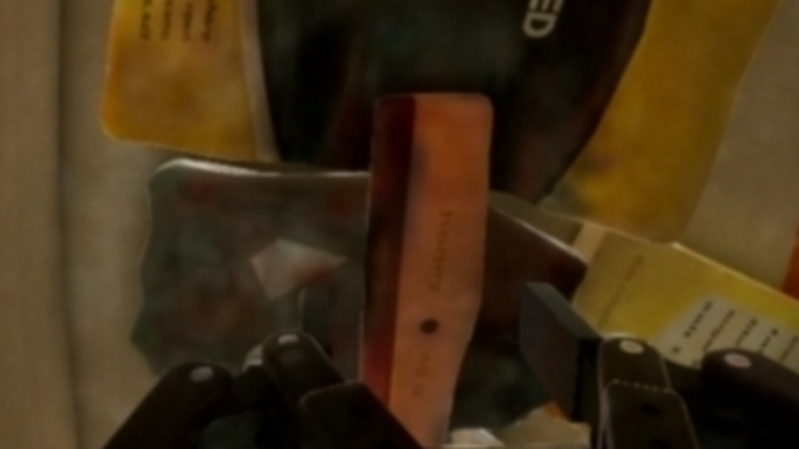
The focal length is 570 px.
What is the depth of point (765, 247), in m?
0.246
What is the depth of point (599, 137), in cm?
13.5
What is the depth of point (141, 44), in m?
0.123
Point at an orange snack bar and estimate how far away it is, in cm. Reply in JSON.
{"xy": [431, 224], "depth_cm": 14.6}
